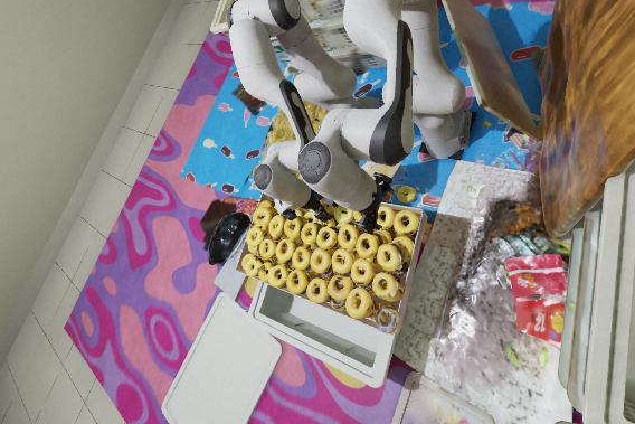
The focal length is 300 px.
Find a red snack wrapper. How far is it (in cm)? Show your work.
Pixel: (539, 272)
Edge pixels: (534, 255), (536, 294)
Apparent size = √((536 − 534)² + (294 − 255)²) = 39 px
Real size ≈ 11.1 cm
Depth = focal length × real size ÷ apparent size = 300 × 11.1 ÷ 39 = 85.4 cm
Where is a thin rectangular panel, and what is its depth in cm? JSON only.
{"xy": [506, 94], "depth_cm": 100.0}
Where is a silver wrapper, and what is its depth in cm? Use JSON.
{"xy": [496, 252], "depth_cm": 97.7}
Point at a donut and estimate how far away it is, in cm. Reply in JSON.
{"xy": [388, 266], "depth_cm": 88.2}
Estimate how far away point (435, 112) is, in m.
0.89
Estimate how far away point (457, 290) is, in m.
1.03
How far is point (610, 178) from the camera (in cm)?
53.1
